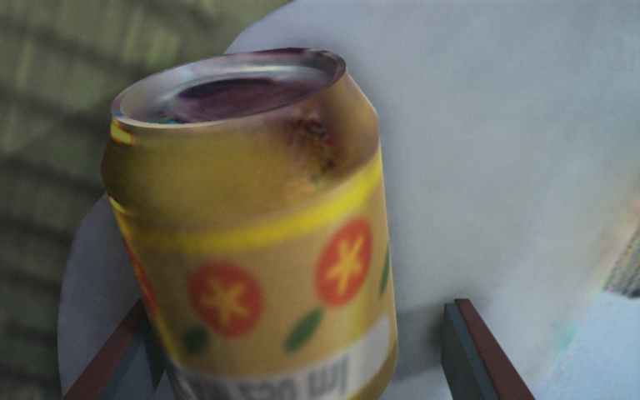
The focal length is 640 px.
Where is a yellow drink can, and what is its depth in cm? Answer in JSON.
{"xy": [277, 185], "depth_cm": 12.7}
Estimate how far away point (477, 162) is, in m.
0.170
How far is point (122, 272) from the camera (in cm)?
19.7
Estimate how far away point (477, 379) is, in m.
0.144
